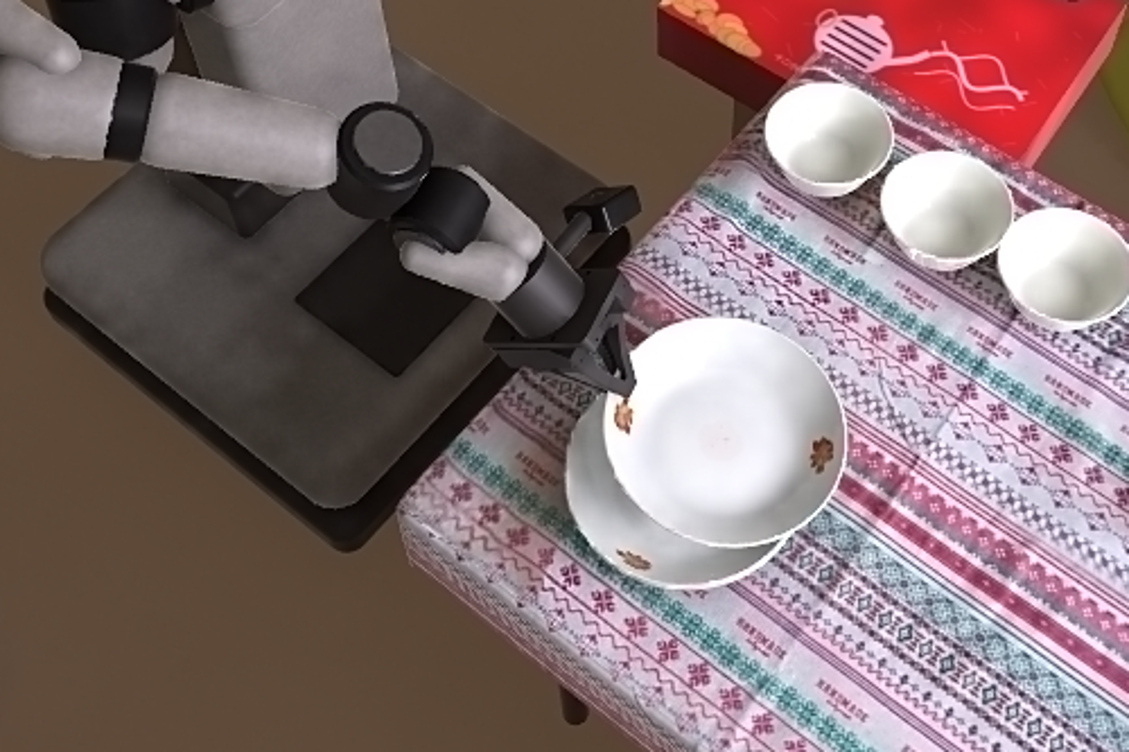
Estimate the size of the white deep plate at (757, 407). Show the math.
Actual size ~ 17.7 cm
Opposite edges: (602, 431), (846, 431)
Apparent size = 846 - 602 = 244 px
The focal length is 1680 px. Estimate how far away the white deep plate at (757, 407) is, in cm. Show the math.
Depth = focal length * actual size / apparent size = 1680 * 17.7 / 244 = 121.9 cm
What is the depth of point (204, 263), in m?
1.802
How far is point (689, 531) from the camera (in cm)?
116.7
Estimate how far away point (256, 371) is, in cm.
172.4
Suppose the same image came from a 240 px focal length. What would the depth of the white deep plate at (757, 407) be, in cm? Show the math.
Depth = focal length * actual size / apparent size = 240 * 17.7 / 244 = 17.4 cm
